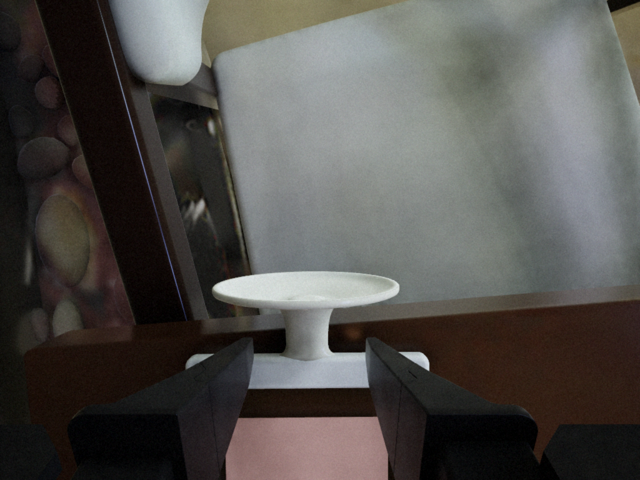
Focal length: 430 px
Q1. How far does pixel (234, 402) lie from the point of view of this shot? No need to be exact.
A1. In this image, the depth of pixel (234, 402) is roughly 15 centimeters.

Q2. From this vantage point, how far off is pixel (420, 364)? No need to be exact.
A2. The z-distance from the camera to pixel (420, 364) is 21 centimeters.

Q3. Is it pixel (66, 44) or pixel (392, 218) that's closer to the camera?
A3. In the depth comparison of pixel (66, 44) and pixel (392, 218), the closer one is pixel (66, 44).

